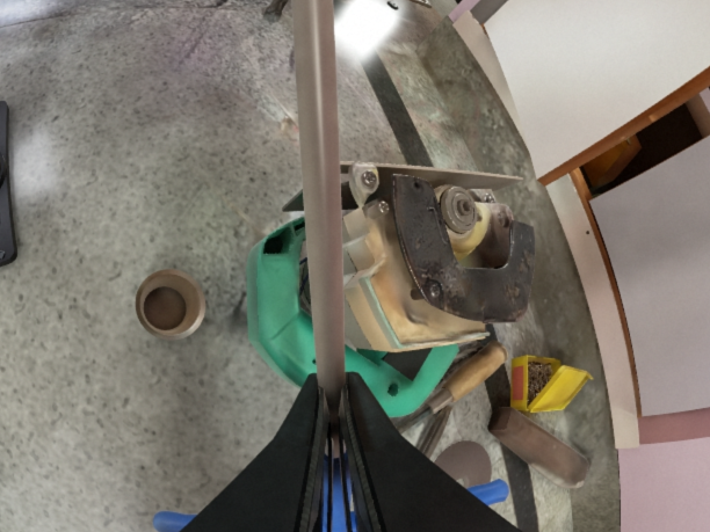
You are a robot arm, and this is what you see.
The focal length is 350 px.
How far does the grey round flange @ (x=451, y=210) lie from the point of view of this shot? A rough figure will do. Tell me briefly. -> 21 cm, roughly.
How far does the wooden handled chisel @ (x=477, y=365) lie from the point of view of this shot? A rough figure will do. Tell me briefly. -> 39 cm, roughly.
How far does the spot at pixel (x=248, y=345) lie from the point of view of this shot? A rough figure will do. Tell me briefly. -> 32 cm, roughly.
How far does the beige-brown cup @ (x=161, y=312) lie from the point of view of this shot? A rough figure will do. Tell me briefly. -> 28 cm, roughly.
How far does the brown elongated block @ (x=538, y=446) lie from the point of view of this shot? A rough figure will do. Tell me briefly. -> 42 cm, roughly.
How far does the spot at pixel (x=201, y=445) lie from the point of view of this shot? A rough figure will do. Tell me briefly. -> 27 cm, roughly.
